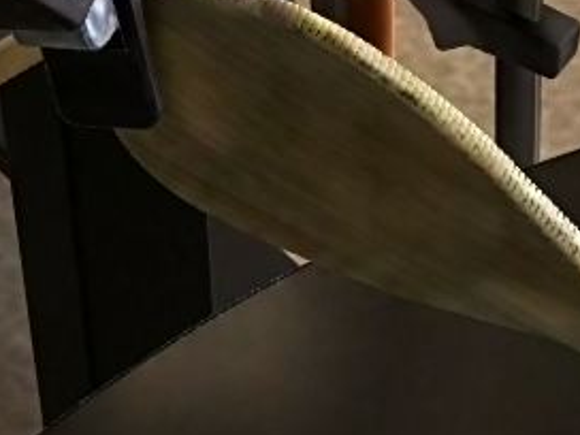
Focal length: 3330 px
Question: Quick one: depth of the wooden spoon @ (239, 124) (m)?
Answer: 0.644 meters

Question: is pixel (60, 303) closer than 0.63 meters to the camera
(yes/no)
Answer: No

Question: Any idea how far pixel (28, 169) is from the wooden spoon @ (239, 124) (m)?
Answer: 0.758 meters

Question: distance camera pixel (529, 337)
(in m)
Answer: 1.042 meters

